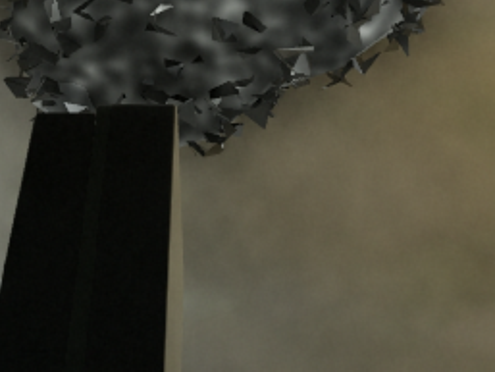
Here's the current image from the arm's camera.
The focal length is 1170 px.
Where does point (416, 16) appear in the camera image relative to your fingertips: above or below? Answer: In the camera image, point (416, 16) is above the fingertips.
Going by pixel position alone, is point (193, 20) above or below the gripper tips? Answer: In the image, point (193, 20) is above the gripper tips.
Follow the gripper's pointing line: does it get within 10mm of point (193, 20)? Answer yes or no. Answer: no
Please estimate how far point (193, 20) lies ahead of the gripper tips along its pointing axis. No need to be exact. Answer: Still 7cm.
